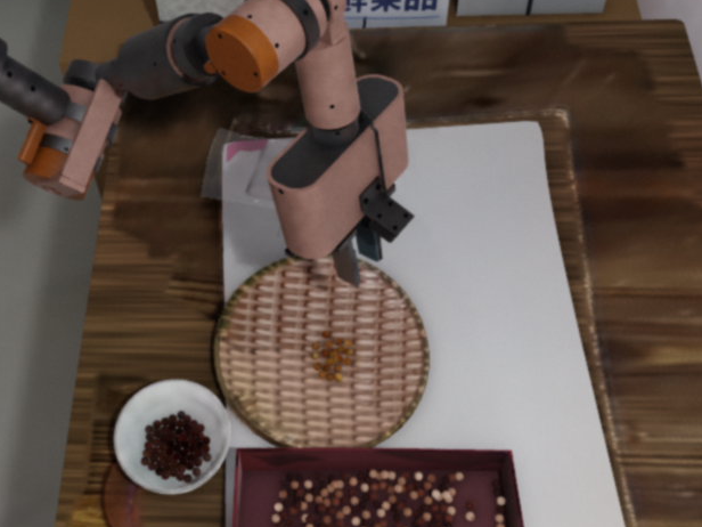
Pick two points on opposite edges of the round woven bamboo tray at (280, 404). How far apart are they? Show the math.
Actual size ≈ 21.5 cm
Opposite edges: (214, 348), (429, 351)
Apparent size = √((429 − 214)² + (351 − 348)²) = 215 px
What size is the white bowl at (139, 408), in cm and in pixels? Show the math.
Actual size ≈ 11.1 cm
Opposite edges: (113, 436), (229, 436)
Apparent size = 229 − 113 = 116 px
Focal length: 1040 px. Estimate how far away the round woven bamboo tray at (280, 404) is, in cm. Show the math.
Depth = focal length × actual size / apparent size = 1040 × 21.5 / 215 = 104.0 cm
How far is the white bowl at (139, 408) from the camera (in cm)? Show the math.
Depth = focal length × actual size / apparent size = 1040 × 11.1 / 116 = 99.5 cm
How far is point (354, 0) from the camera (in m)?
1.348
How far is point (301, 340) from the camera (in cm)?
106.9
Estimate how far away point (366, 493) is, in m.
0.968
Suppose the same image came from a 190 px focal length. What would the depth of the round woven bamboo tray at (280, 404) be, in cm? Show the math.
Depth = focal length × actual size / apparent size = 190 × 21.5 / 215 = 19.0 cm
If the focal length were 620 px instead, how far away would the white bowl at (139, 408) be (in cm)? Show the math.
Depth = focal length × actual size / apparent size = 620 × 11.1 / 116 = 59.3 cm
